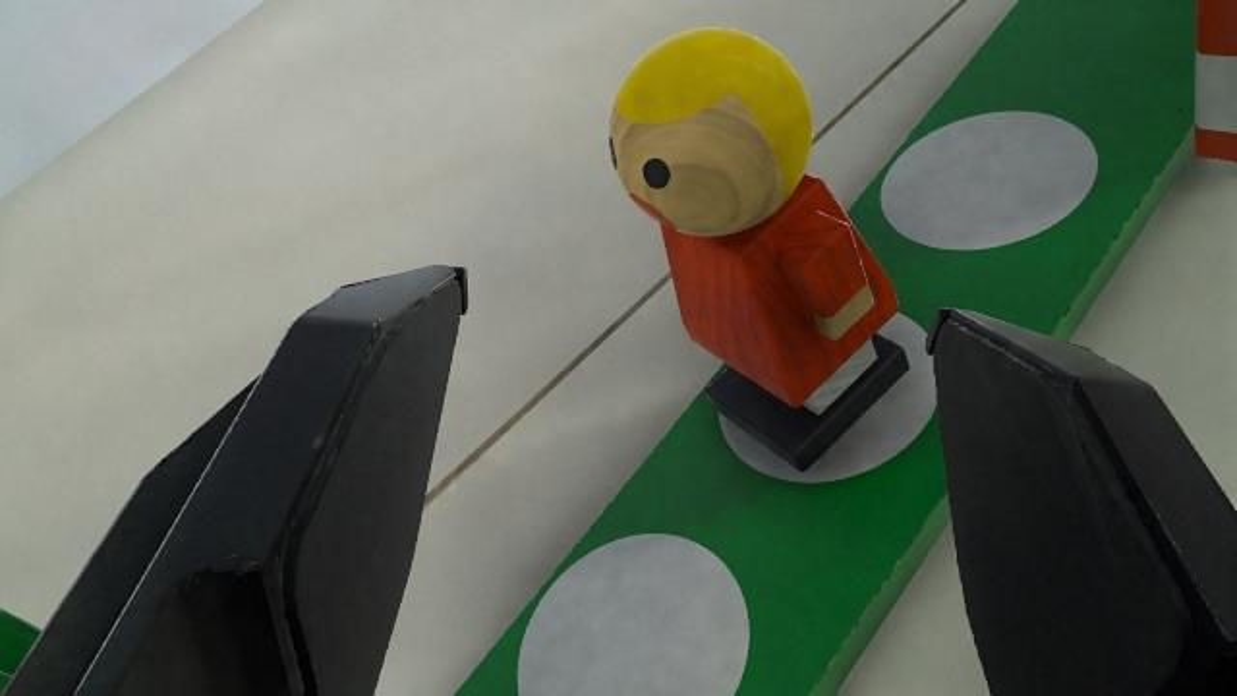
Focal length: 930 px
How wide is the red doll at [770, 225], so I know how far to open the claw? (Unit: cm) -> 3.3
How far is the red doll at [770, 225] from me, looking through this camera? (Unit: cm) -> 14.2
